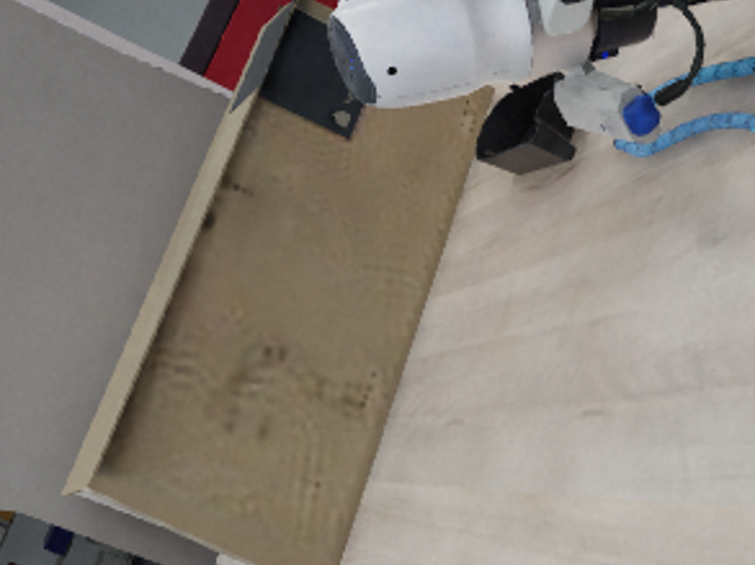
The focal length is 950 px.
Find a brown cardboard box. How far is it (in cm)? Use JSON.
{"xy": [269, 267], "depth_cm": 123.7}
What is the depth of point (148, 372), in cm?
115.0
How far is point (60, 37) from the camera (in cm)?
182.3
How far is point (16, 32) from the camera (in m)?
1.79
